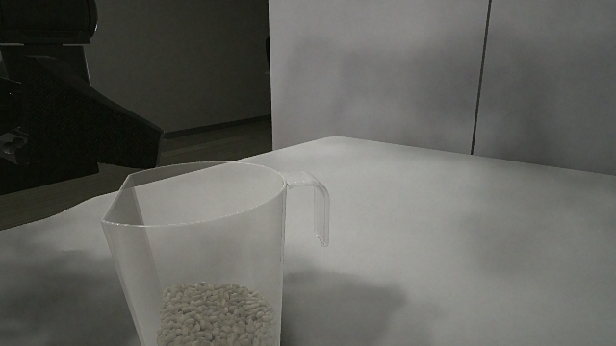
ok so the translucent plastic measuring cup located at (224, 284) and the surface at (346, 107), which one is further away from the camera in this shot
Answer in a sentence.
As for the translucent plastic measuring cup located at (224, 284) and the surface at (346, 107), the farther away is the surface at (346, 107).

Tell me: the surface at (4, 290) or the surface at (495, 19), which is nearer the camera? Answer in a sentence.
For the surface at (4, 290) versus the surface at (495, 19), closer to the camera is the surface at (4, 290).

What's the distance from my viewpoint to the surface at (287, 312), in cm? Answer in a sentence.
The depth of the surface at (287, 312) is 19.2 centimeters.

